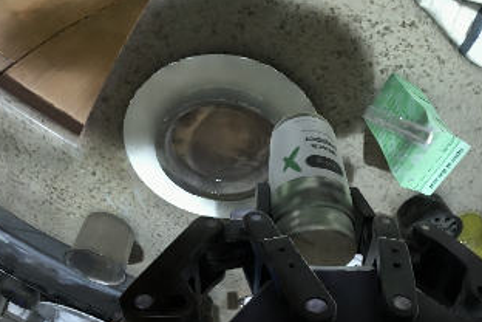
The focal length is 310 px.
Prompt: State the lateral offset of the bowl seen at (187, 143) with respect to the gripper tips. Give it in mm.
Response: 105 millimetres left to line up with the bowl seen at (187, 143).

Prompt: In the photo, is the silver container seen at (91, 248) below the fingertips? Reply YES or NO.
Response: YES.

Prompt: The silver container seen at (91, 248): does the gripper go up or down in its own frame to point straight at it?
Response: In the gripper's frame, the vertical direction toward the silver container seen at (91, 248) is down.

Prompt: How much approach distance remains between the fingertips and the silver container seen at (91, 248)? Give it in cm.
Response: Around 16.0 centimetres to go.

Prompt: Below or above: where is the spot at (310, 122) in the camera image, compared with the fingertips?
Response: In the camera image, the spot at (310, 122) is above the fingertips.

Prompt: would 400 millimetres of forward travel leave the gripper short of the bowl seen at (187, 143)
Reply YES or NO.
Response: NO

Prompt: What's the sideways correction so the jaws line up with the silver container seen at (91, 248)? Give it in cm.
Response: 25.8 centimetres left to line up with the silver container seen at (91, 248).

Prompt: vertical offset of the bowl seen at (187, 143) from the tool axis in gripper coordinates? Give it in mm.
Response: The gripper's vertical error to the bowl seen at (187, 143), expressed in its own frame, is 15 millimetres down.

